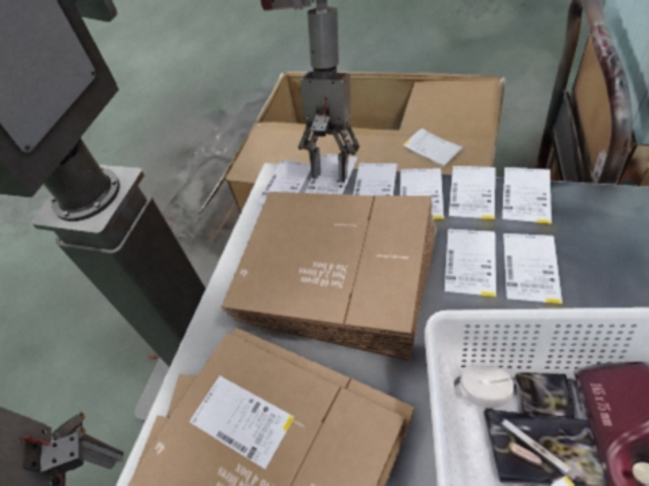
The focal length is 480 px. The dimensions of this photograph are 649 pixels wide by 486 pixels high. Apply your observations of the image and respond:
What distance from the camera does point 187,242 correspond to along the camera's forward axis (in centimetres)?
196.8

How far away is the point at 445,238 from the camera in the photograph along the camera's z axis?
866 millimetres

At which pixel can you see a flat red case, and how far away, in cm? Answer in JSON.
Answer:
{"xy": [632, 455], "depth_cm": 58.9}

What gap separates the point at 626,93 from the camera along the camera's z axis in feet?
2.73

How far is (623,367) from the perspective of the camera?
64.1 centimetres

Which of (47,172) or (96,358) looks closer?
(47,172)

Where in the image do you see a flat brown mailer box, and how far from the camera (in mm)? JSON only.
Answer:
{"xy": [327, 265], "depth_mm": 771}

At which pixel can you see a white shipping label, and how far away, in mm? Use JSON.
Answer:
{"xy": [533, 254], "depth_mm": 819}

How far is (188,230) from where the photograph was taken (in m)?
2.01

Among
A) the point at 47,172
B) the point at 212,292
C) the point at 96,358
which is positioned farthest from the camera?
the point at 96,358

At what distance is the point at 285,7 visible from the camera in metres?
0.77

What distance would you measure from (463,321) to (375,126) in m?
1.17

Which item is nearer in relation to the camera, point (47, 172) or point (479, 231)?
point (47, 172)

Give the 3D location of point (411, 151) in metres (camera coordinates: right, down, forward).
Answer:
(0.231, -0.245, 1.303)

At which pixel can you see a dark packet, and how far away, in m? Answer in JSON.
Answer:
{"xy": [549, 404], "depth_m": 0.649}

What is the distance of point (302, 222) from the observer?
2.755 feet

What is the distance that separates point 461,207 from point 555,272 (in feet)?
0.64

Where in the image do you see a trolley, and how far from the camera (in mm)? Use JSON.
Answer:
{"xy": [568, 173], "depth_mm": 1206}

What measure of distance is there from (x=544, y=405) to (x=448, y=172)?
27.72 inches

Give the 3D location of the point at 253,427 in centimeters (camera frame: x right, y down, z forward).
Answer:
(-9.9, 25.7, 65.8)

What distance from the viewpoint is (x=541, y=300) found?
765mm

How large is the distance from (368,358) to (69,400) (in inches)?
51.92
